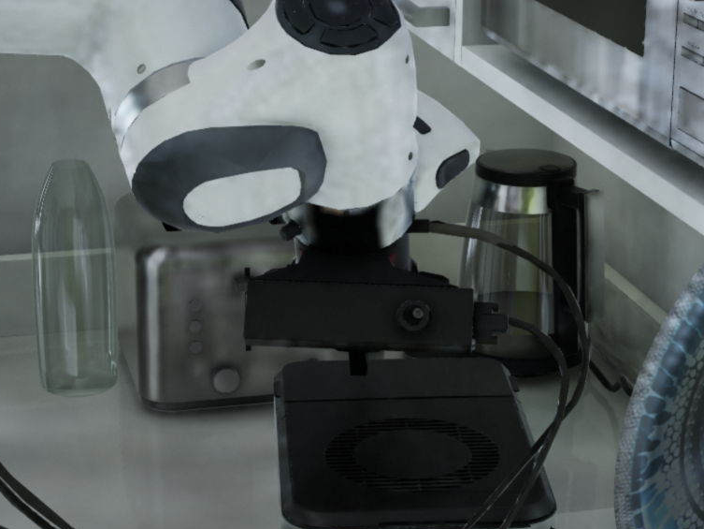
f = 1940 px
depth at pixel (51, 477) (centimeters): 206
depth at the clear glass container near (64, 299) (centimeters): 222
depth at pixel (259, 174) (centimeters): 110
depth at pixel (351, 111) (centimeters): 110
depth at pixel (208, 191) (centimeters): 110
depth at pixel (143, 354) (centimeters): 221
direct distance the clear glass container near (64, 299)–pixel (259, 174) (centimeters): 116
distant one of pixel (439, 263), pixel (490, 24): pixel (439, 263)
